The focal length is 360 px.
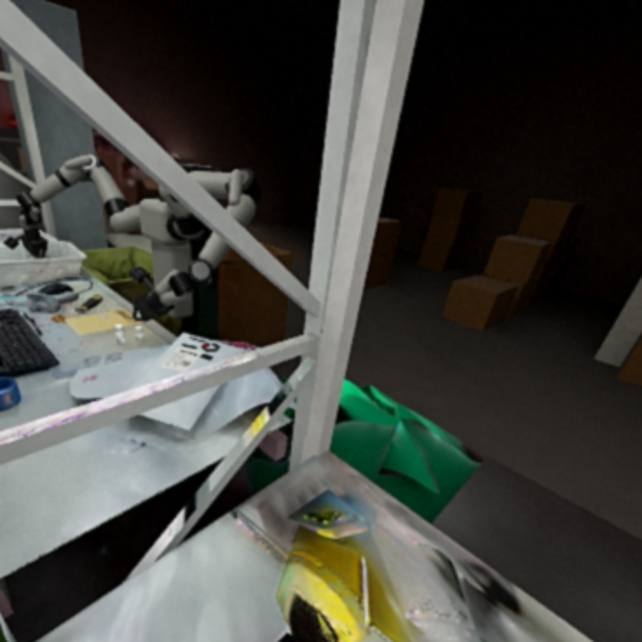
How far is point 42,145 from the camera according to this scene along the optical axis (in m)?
1.802

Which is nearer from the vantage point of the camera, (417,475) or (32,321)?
(417,475)

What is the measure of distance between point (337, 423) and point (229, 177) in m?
0.739

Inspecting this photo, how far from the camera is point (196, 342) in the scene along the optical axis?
2.949ft

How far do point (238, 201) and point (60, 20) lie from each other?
1641mm

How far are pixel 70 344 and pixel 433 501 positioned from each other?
1.213 metres

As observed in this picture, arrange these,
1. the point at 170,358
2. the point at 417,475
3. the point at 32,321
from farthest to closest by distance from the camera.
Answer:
the point at 32,321
the point at 417,475
the point at 170,358

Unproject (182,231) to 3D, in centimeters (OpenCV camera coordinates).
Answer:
(-47.1, -28.1, 119.8)

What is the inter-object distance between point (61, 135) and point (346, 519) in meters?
2.270

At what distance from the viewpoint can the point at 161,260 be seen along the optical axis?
1.326 meters

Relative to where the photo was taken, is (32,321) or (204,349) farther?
(32,321)

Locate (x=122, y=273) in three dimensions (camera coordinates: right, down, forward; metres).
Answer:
(-1.217, -0.269, 2.114)

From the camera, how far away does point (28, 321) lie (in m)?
1.054

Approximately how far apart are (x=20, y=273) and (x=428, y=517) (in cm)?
174.1

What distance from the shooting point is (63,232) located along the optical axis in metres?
1.959

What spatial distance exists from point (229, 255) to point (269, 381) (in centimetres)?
184.5

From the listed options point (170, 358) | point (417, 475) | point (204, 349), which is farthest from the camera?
point (417, 475)

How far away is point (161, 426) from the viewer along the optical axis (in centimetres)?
68.3

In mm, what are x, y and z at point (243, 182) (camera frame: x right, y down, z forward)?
(-227, -362, 1032)

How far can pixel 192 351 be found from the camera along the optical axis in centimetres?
86.2

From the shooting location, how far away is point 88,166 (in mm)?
1379

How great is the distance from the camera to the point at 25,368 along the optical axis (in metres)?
0.798
